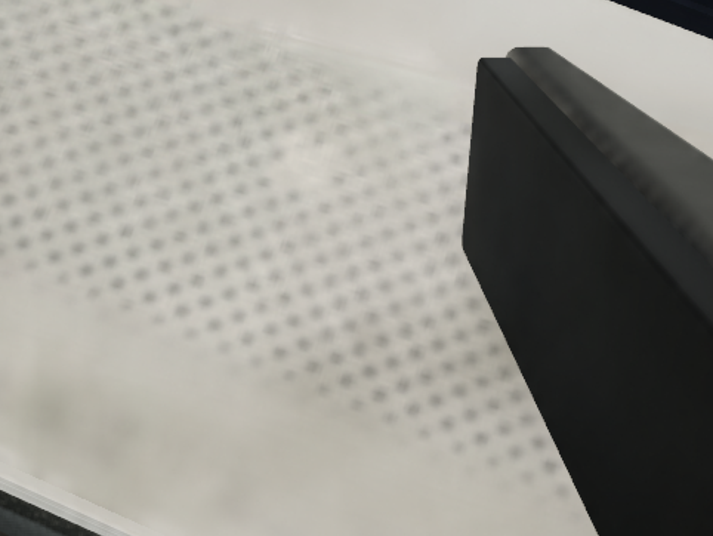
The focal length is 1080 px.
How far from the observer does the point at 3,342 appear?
0.468 feet

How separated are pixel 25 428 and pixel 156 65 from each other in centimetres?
5.7

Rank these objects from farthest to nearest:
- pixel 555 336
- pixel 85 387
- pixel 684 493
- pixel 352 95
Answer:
pixel 352 95
pixel 85 387
pixel 555 336
pixel 684 493

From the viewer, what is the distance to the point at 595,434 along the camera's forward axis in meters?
0.071

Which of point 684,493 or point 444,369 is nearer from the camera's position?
point 684,493

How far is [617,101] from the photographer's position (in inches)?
3.51

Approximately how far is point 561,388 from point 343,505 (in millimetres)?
66

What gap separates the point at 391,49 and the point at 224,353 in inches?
2.13

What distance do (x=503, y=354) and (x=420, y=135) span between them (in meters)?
0.035

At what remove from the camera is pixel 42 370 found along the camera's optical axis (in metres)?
0.142

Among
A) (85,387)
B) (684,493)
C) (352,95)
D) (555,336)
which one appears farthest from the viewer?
(352,95)

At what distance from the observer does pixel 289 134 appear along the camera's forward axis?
15.9 centimetres

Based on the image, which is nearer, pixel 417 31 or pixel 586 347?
pixel 586 347

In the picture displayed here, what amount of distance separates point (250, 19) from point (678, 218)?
110 mm

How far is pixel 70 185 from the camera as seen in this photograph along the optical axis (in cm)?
15.2

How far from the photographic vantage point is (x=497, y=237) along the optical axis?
3.88 inches

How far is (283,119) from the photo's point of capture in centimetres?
16.0

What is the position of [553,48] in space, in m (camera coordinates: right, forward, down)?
(0.030, 0.169, -0.033)

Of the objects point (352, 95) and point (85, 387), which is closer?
point (85, 387)

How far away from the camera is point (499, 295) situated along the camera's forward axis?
0.098 metres

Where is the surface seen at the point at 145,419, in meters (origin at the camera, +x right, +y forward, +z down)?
(-0.028, 0.141, 0.020)

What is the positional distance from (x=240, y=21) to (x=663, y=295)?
0.384 feet

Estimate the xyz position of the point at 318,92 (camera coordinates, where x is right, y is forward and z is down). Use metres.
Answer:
(-0.006, 0.162, -0.026)
